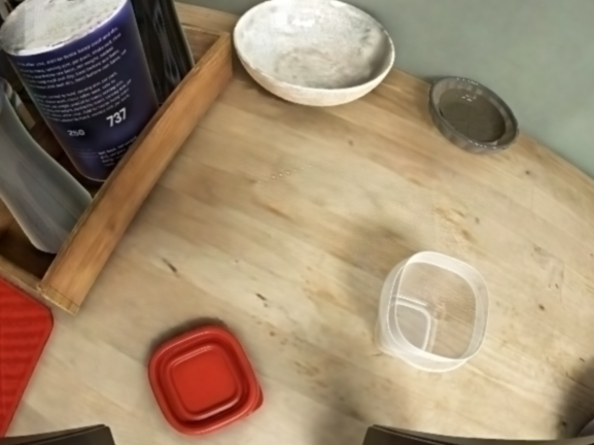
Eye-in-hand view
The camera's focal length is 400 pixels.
Input: How far apart sideways are the gripper tips and the surface at (538, 147), and in what direction?
Output: Around 322 mm to the right.
Input: How far apart sideways are the gripper tips and the red lid at pixel (218, 368), and in what direction?
Output: Around 14 mm to the left.
Input: How far apart sideways are the gripper tips and the dark canister at pixel (92, 82), and in what direction?
Output: Around 88 mm to the left.
Input: How far apart sideways are the gripper tips and the clear lunchbox at pixel (443, 311), and in what direction?
Output: Around 146 mm to the right.
